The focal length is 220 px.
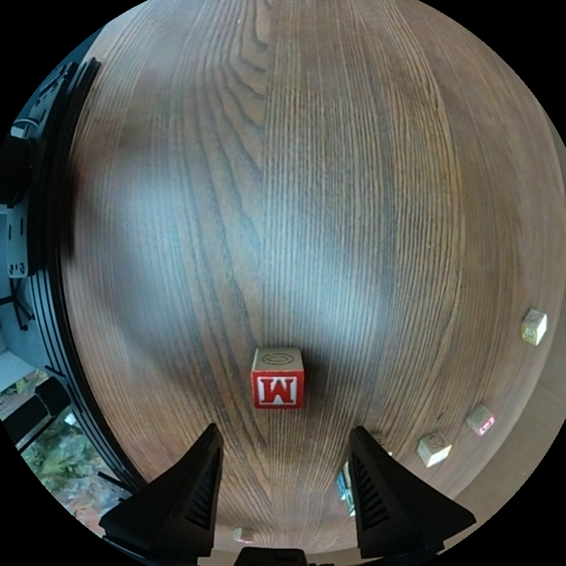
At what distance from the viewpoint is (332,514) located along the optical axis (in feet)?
0.678

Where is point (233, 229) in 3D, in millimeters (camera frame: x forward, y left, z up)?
(131, 31, 34)

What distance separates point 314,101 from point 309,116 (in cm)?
1.5

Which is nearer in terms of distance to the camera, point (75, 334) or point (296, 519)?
point (75, 334)

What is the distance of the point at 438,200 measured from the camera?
0.127 meters

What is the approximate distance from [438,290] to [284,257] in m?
0.123

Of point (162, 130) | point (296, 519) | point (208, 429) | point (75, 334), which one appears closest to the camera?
point (208, 429)

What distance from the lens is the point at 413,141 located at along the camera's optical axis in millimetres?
119

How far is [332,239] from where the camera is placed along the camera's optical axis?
132 mm

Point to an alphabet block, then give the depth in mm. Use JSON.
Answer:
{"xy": [278, 379], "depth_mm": 116}

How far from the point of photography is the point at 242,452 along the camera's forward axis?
166 mm

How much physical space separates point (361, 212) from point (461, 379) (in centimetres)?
20.4

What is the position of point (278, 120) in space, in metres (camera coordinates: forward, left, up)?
(0.117, 0.003, 0.110)

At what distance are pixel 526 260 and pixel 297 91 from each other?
0.980ft

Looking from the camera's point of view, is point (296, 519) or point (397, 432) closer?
point (397, 432)

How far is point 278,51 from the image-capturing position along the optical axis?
10.3 centimetres

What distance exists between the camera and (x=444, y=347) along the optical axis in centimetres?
14.8

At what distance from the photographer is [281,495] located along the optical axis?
0.609ft
